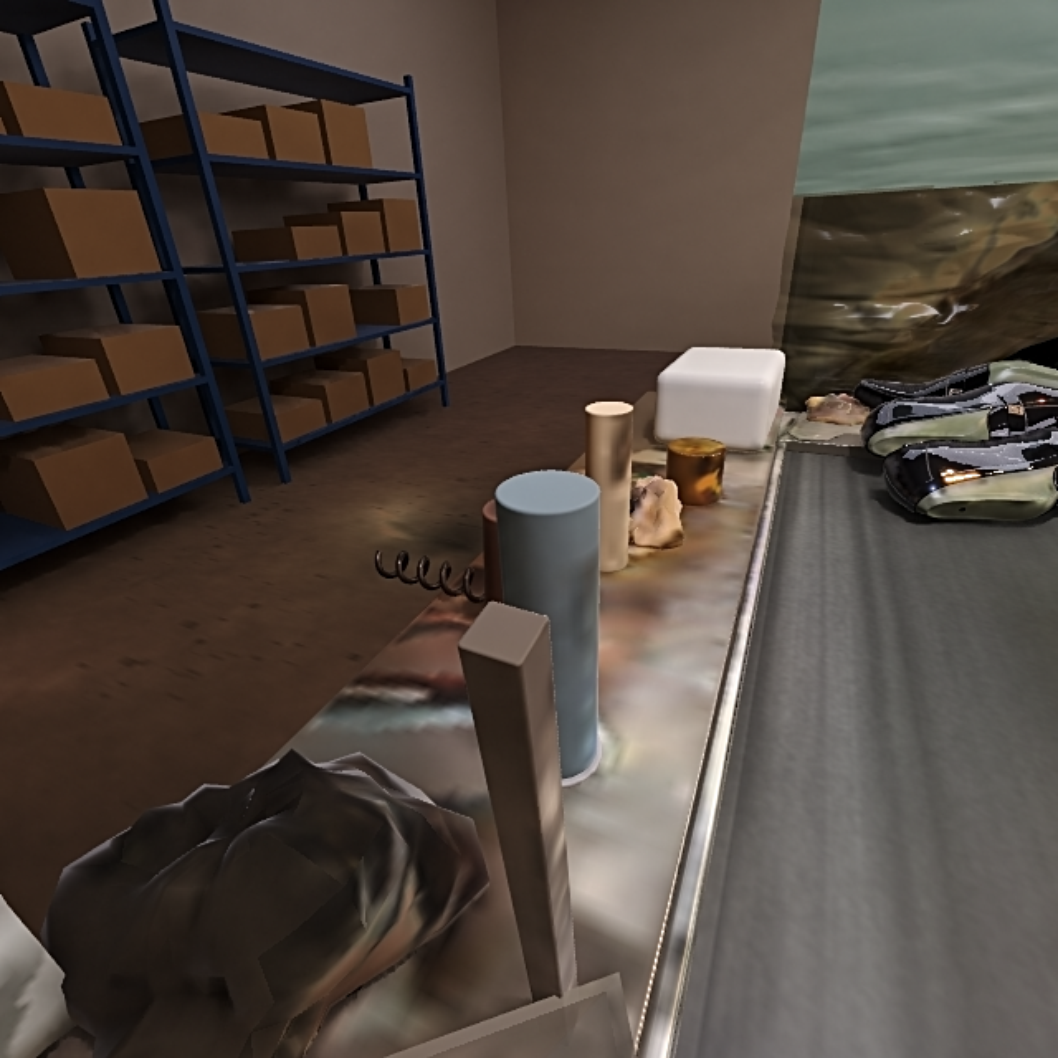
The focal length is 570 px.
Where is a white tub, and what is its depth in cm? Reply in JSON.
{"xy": [746, 392], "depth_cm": 74.0}
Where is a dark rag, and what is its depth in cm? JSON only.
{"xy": [257, 972], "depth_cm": 19.6}
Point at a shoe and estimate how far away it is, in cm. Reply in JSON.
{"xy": [1032, 465], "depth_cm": 57.6}
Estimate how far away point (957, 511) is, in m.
0.582
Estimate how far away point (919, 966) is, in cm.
24.9
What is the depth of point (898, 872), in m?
0.285
